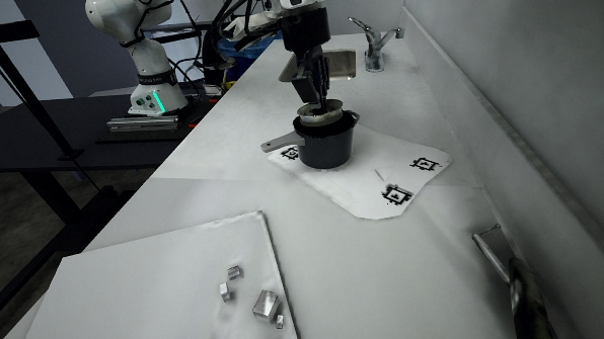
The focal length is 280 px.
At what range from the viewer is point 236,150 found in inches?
24.43

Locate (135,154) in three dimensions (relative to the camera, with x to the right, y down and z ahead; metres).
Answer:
(-0.561, -0.051, 0.927)

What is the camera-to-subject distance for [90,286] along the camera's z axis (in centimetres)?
36.3

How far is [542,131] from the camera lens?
0.346 meters

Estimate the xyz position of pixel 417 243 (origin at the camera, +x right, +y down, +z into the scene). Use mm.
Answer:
(157, 101, 386)

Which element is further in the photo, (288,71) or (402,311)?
(288,71)

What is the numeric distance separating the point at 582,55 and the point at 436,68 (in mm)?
478

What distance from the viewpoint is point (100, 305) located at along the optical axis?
341 mm

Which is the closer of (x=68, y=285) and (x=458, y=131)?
(x=68, y=285)

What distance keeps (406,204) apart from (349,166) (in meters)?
0.134

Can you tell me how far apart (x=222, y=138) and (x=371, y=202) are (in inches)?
15.60

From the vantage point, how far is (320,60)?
466 mm

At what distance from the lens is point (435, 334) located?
11.56 inches

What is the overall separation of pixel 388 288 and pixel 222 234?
0.242 m

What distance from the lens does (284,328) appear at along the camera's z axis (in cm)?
30.2

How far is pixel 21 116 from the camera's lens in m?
1.305

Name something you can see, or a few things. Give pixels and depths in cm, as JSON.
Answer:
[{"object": "faucet base plate", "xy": [377, 67], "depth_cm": 94.1}, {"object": "black pot", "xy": [316, 143], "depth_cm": 48.9}, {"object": "white paper sheet", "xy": [376, 167], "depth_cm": 52.3}, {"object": "faucet lever handle", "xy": [375, 36], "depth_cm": 96.6}]

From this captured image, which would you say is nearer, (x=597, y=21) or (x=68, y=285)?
(x=597, y=21)
